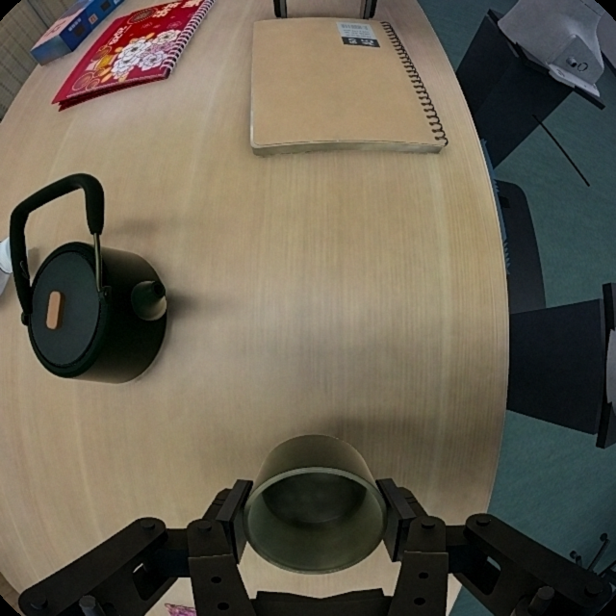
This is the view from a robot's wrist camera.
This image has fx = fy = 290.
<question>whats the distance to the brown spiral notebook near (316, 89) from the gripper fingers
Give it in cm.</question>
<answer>About 27.8 centimeters.</answer>
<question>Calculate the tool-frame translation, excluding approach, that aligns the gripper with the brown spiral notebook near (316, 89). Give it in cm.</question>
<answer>Right: 0.4 centimeters; up: 27.4 centimeters.</answer>
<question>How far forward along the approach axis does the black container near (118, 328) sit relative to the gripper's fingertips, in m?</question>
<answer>About 0.012 meters.</answer>
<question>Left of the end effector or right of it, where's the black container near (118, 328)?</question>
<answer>Left.</answer>
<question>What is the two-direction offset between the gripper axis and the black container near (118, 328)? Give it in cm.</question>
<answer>Left: 10.3 centimeters; up: 7.8 centimeters.</answer>
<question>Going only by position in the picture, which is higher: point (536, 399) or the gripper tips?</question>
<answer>Point (536, 399).</answer>
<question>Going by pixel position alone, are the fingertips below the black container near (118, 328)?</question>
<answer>Yes.</answer>
